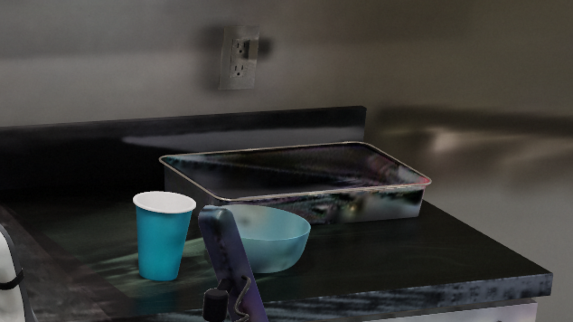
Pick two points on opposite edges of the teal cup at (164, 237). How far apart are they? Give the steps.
Real span ~ 13.9 cm
Endpoints: (164, 191), (164, 281)
Span in the image = 281 - 191 = 90 px
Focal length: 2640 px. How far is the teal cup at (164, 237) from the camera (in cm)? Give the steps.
Depth = focal length * real span / span in the image = 2640 * 13.9 / 90 = 407.7 cm
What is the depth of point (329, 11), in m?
4.592
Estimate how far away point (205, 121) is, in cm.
451.2
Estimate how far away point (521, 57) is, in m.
4.837
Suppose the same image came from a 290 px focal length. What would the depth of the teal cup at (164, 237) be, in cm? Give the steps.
Depth = focal length * real span / span in the image = 290 * 13.9 / 90 = 44.8 cm
